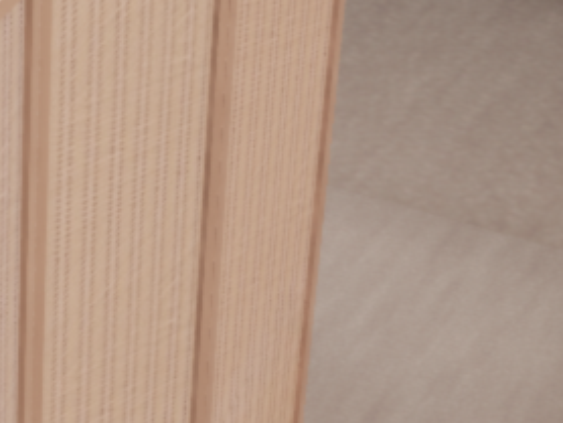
Between pixel (302, 347) and pixel (41, 343), which is at greater depth? Pixel (302, 347).
Given 10 m, is pixel (300, 199) nearer the camera than that? Yes.
Depth to pixel (310, 284), please. 4.74 m.
Which one is more distant from the lens: pixel (300, 411) or pixel (106, 110)? Pixel (300, 411).
More than 7 m between the camera and pixel (86, 308)? No.
